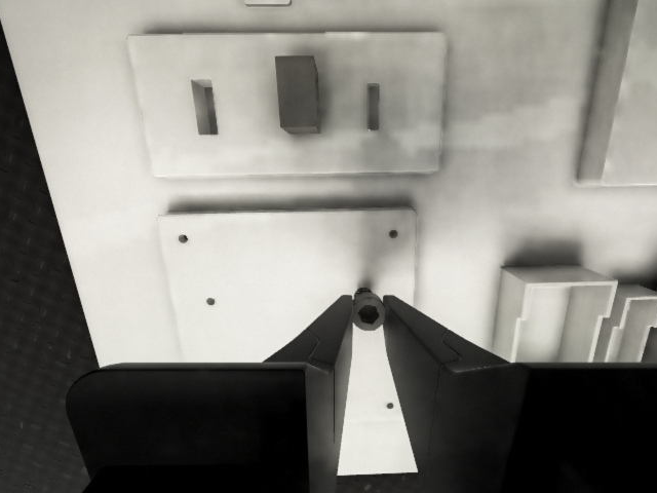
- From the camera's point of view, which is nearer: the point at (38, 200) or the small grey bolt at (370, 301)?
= small grey bolt at (370, 301)
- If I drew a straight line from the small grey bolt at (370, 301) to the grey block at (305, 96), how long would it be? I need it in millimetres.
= 73
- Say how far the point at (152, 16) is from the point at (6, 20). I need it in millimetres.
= 54
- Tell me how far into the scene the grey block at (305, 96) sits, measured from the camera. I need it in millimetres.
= 91
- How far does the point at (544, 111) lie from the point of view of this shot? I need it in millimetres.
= 109
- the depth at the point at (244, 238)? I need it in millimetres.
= 122
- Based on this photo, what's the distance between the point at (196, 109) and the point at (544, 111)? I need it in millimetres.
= 142
